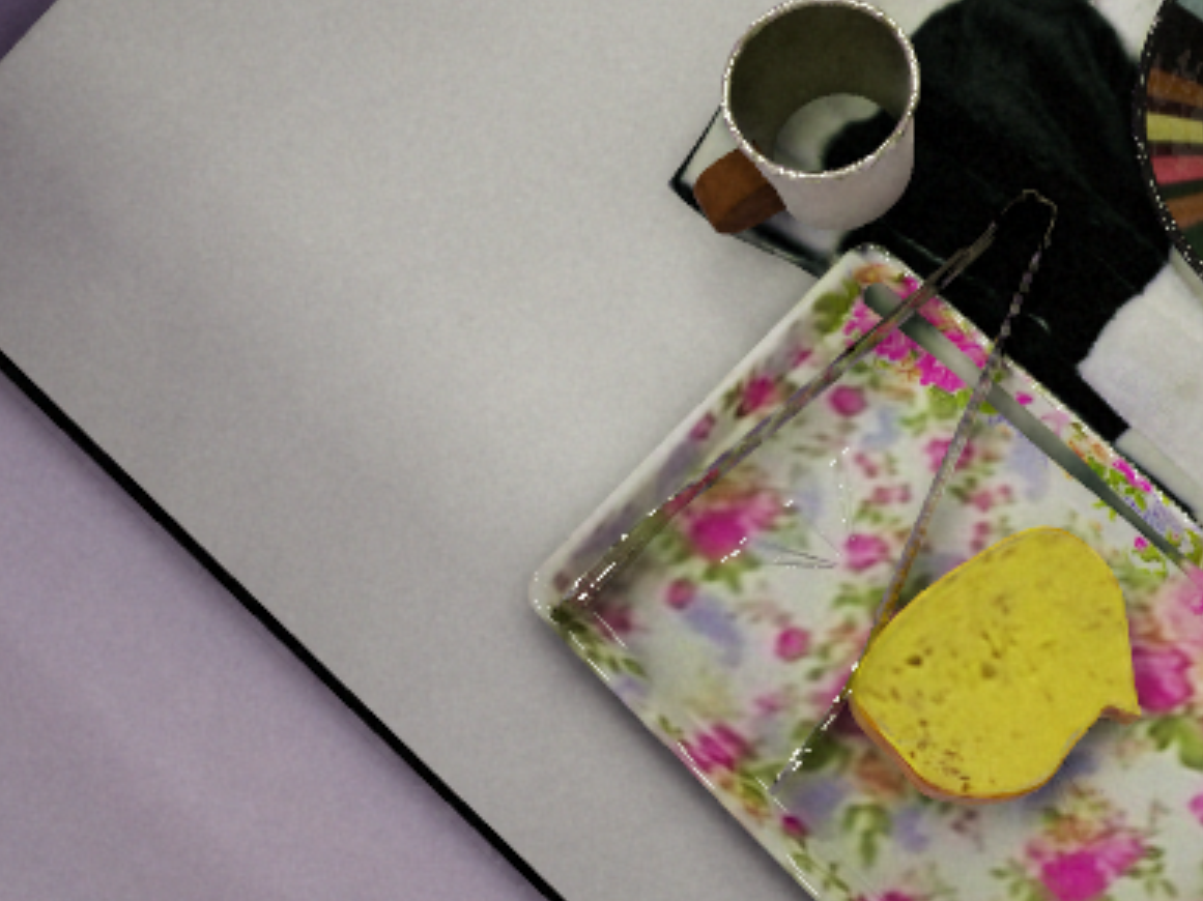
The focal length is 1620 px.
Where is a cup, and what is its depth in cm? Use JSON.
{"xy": [750, 187], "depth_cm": 67.1}
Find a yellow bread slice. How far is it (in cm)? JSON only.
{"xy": [955, 672], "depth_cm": 64.3}
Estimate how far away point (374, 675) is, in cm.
71.2
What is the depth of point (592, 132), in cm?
75.1
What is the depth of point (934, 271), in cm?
69.8
